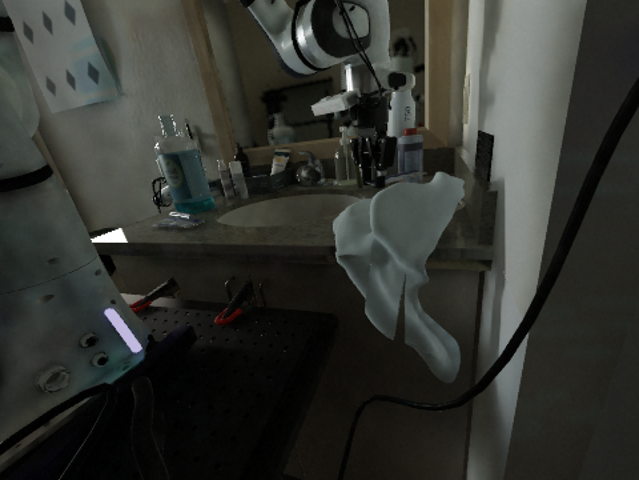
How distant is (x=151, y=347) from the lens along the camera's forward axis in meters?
0.405

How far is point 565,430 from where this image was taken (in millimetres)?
257

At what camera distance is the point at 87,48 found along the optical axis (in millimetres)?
1141

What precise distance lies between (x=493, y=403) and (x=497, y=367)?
0.325m

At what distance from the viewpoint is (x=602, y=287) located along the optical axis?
0.653ft

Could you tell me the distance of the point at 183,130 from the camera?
3.792ft

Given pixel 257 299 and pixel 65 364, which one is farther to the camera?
pixel 257 299

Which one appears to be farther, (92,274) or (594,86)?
(92,274)

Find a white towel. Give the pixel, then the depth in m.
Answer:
(406, 240), 0.349 m

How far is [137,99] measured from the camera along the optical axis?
3.878 ft

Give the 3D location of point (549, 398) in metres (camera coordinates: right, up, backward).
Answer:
(0.213, -0.146, -0.250)

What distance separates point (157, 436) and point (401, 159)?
0.699 metres

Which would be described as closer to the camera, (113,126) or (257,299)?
(257,299)

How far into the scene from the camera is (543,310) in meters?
0.221

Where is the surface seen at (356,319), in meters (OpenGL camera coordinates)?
(0.073, -0.155, -0.541)

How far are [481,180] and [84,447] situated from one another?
1.730 ft

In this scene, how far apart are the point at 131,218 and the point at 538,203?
5.662 ft

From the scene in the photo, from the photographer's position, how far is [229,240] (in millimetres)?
568

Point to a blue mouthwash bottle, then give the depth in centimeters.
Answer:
(179, 178), 79.3 centimeters
